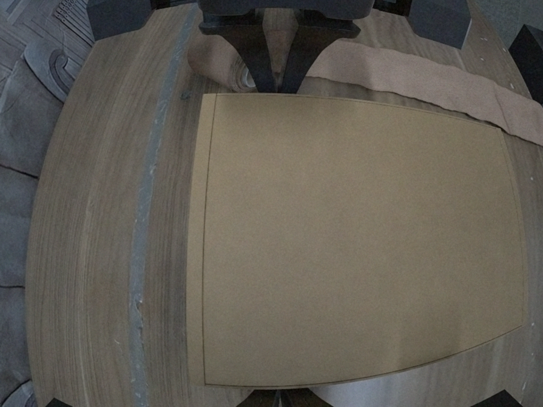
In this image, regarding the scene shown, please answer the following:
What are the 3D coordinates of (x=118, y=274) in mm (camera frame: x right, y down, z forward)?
(-161, 74, 232)

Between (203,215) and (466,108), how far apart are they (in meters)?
0.265

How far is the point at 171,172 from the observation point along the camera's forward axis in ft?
0.810

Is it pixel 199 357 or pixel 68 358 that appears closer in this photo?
pixel 199 357

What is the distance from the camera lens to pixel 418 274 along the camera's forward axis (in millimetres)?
107

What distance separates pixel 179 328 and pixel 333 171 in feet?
0.632

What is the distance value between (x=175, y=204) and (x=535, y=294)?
0.373 m

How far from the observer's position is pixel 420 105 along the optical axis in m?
0.214

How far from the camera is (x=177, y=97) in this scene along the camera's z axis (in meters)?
0.273

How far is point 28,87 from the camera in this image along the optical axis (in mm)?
274

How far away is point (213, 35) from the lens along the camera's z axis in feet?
0.706

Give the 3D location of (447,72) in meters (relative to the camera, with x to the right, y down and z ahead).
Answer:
(0.194, -0.145, 0.213)

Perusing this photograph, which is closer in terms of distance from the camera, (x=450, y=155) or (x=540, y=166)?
(x=450, y=155)

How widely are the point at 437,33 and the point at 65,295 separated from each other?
421 mm

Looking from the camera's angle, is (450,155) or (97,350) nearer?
(450,155)

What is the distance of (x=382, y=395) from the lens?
160 mm

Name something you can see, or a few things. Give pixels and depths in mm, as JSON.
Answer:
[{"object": "cardboard box", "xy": [417, 274], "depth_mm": 107}]

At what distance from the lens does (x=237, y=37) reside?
0.326 ft
